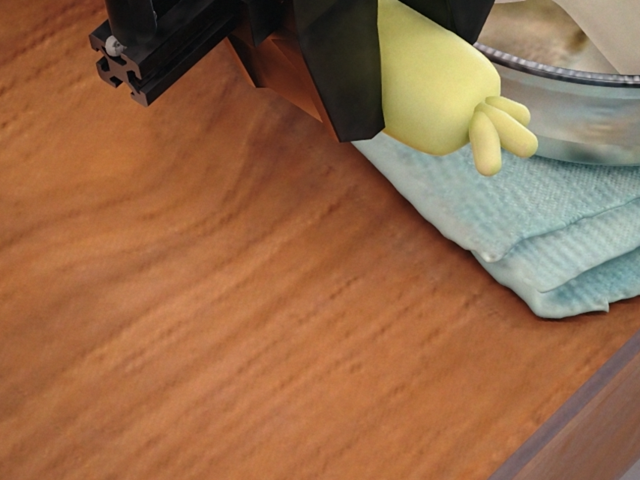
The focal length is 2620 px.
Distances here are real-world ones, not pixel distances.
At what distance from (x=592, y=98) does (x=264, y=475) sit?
0.090 metres

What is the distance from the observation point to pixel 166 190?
0.494 metres

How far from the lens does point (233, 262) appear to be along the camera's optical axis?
0.482m

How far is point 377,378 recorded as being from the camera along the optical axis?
0.463 meters

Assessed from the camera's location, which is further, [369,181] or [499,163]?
[369,181]

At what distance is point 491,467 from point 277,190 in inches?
3.00

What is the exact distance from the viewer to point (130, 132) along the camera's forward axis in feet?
1.657

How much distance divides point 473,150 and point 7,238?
10.5cm

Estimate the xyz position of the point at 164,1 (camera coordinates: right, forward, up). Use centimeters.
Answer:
(-2.3, 38.9, 3.5)

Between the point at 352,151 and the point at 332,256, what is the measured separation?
0.093 ft

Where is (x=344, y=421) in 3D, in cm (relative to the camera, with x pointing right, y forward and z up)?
(0.4, 45.6, -3.1)

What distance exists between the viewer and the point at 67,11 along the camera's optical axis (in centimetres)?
52.9

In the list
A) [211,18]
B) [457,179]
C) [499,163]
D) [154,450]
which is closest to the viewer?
[211,18]

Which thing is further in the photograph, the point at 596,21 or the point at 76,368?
the point at 596,21

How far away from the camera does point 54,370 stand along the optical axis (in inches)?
18.20

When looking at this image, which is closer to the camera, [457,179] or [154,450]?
[154,450]

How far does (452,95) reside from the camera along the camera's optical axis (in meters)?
0.422

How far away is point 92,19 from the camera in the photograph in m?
0.528

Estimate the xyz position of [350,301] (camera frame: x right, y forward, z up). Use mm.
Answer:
(5, 476, -11)

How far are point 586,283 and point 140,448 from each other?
0.088 m

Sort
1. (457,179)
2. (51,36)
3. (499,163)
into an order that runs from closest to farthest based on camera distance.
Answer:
(499,163) → (457,179) → (51,36)

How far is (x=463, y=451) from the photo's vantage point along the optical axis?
452 millimetres
